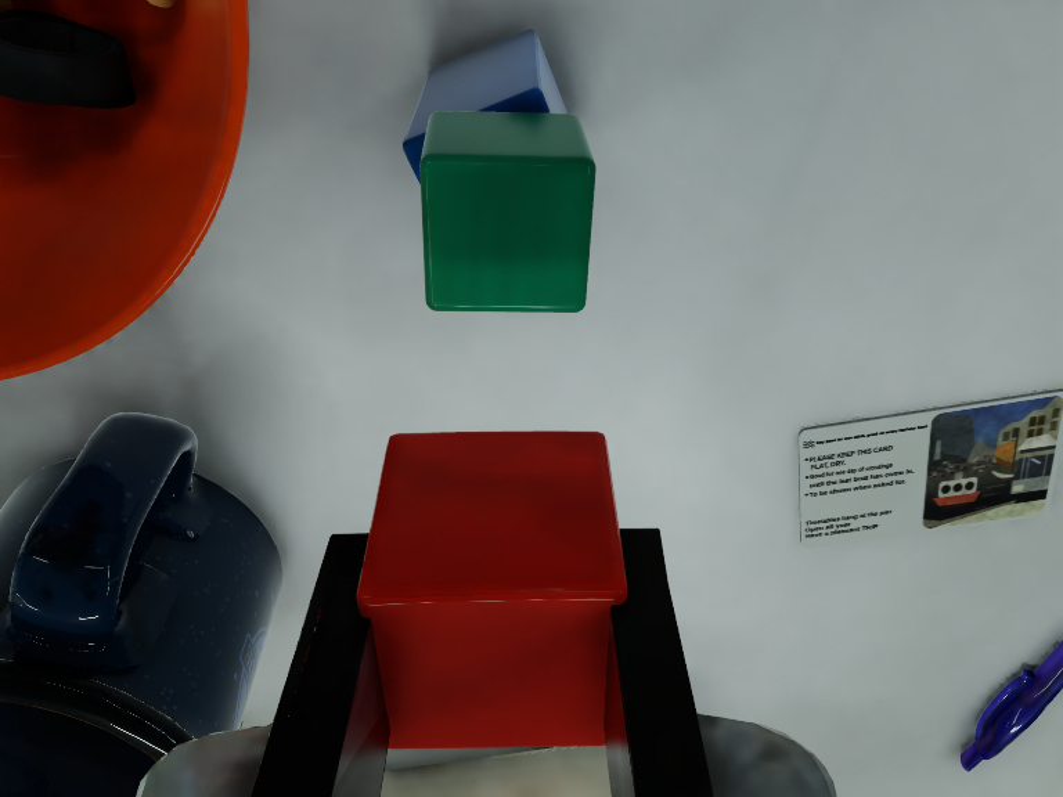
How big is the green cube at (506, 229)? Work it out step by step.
Actual span ≈ 3.8 cm
Opposite edges: (505, 312), (509, 112)
Span in the image = √((509 − 505)² + (312 − 112)²) = 200 px
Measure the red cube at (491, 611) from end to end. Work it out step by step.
Actual span ≈ 4.0 cm
Opposite edges: (489, 431), (493, 748)
Span in the image = √((493 − 489)² + (748 − 431)²) = 317 px
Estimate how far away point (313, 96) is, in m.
0.219
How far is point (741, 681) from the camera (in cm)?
35.1
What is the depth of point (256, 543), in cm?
28.9
